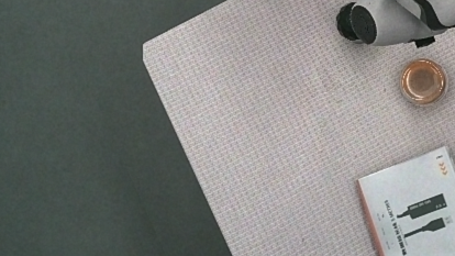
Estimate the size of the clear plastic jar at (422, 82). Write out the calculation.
Physical size ≈ 8.7 cm
Opposite edges: (399, 82), (448, 82)
Size in the image = 448 − 399 = 49 px
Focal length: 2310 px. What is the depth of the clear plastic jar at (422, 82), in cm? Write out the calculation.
Depth = focal length × physical size ÷ size in the image = 2310 × 8.7 ÷ 49 = 410.1 cm
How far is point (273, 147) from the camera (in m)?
4.210
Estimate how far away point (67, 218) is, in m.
4.946
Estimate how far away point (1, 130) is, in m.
4.989
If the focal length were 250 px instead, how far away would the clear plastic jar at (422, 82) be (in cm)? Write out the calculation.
Depth = focal length × physical size ÷ size in the image = 250 × 8.7 ÷ 49 = 44.4 cm
